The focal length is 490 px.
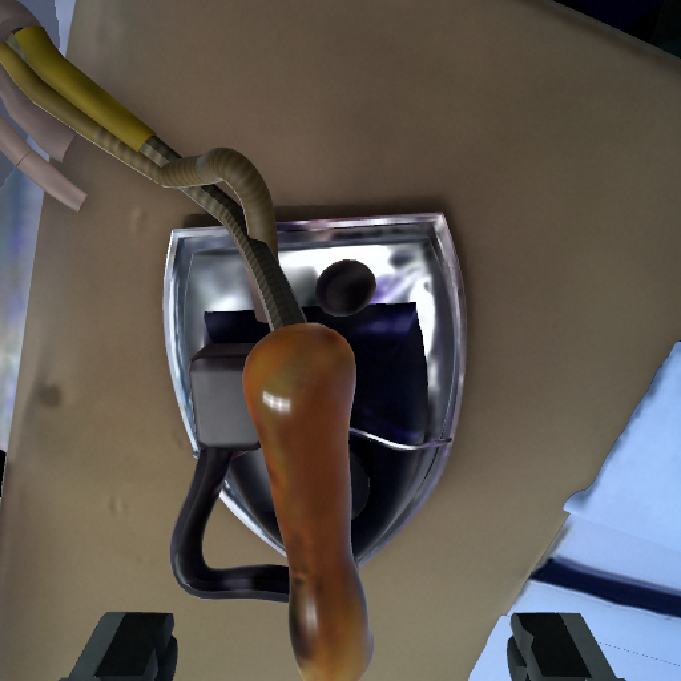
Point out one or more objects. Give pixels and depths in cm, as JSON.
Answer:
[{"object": "silver steam iron", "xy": [325, 490], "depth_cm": 15.7}]

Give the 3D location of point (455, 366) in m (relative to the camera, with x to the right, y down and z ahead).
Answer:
(0.060, 0.014, 0.257)

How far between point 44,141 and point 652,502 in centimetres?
37.4

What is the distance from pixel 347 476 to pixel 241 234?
112mm

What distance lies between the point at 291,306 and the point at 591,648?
118 millimetres

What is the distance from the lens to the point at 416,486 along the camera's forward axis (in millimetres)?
265

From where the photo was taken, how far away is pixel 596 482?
287 mm

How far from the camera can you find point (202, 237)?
233mm

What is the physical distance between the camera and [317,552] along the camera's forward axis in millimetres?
170

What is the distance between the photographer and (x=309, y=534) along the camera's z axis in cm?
16.4

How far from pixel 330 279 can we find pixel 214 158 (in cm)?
6.6

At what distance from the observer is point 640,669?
333 millimetres

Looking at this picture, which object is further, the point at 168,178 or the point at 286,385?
the point at 168,178

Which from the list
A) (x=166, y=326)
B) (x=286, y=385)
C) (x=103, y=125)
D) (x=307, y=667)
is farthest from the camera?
(x=166, y=326)

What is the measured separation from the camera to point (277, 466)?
0.493 feet

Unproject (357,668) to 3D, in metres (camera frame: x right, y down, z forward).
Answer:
(0.007, 0.135, 0.203)

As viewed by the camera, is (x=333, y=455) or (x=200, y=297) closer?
(x=333, y=455)

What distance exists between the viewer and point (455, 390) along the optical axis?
258 mm
